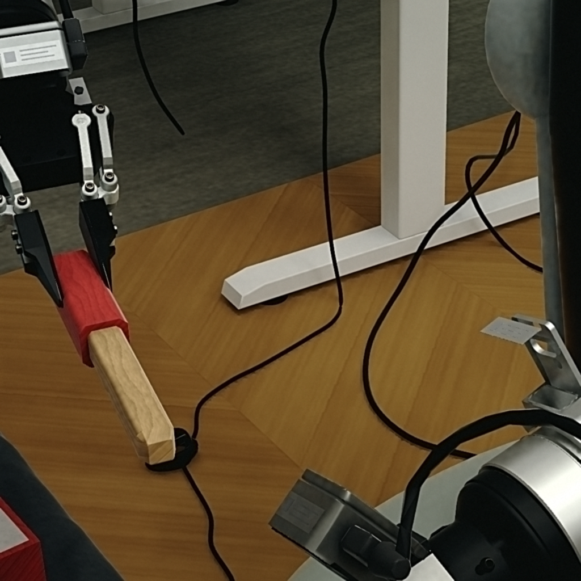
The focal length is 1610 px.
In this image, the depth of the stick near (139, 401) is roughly 0.77m.
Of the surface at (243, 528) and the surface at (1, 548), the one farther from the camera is the surface at (243, 528).
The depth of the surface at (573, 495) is 0.66m.
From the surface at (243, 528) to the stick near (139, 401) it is 0.92m.
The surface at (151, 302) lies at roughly 2.07m from the camera.
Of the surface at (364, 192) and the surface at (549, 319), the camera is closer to the surface at (549, 319).
